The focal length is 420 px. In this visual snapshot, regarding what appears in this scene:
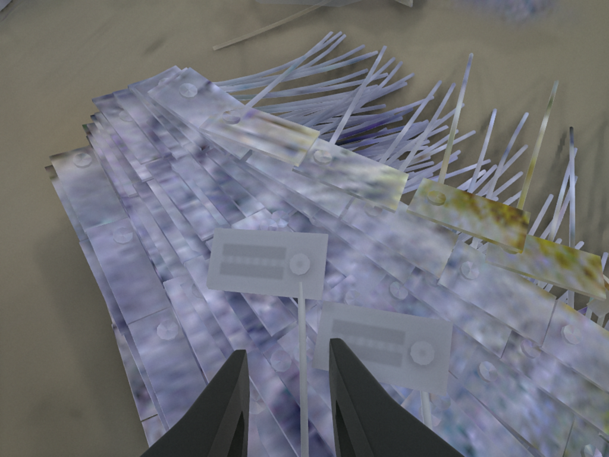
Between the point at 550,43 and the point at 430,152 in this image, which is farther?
the point at 550,43

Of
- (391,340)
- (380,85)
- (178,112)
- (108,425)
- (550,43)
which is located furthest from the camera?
(550,43)

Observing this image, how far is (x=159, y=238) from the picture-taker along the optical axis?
146 millimetres

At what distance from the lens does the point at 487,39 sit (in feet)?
0.91

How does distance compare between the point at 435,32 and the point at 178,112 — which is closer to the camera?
the point at 178,112

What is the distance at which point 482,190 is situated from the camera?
197mm

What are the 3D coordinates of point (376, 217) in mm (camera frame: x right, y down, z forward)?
(25, -4, 149)

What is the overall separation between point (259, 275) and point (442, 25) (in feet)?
0.77

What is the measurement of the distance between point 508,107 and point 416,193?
144mm

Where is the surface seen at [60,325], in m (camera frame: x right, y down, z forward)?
(-0.114, 0.045, 0.197)

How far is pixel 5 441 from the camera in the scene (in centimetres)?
17.7

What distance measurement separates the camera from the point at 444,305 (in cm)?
14.3

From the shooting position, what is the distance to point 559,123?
0.817 ft

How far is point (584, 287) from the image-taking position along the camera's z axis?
0.461 feet

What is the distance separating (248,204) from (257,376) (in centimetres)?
5.8

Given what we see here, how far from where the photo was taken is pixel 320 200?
0.484 feet

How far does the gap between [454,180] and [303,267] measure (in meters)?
0.14

